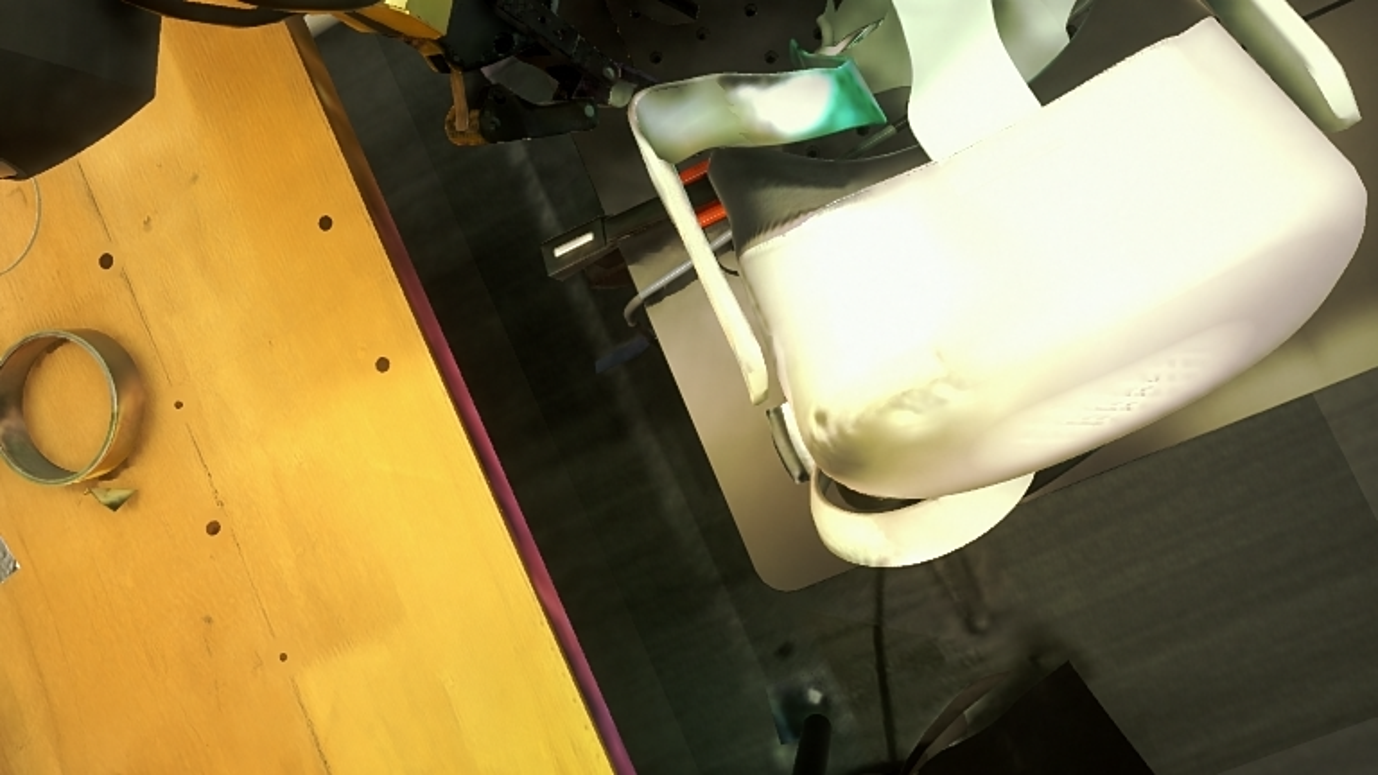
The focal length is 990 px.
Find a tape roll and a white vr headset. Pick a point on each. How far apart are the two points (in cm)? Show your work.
Tape roll: pixel (124, 442), depth ≈ 52.8 cm
White vr headset: pixel (1075, 295), depth ≈ 24.6 cm
Gap across the image ≈ 40.0 cm
Depth gap = 52.8 - 24.6 = 28.2 cm
Distance = √(gap across the image² + depth gap²) = √(40.0² + 28.2²) = 48.9 cm
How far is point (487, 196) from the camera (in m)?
1.412
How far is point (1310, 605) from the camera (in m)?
1.213
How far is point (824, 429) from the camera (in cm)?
27.4
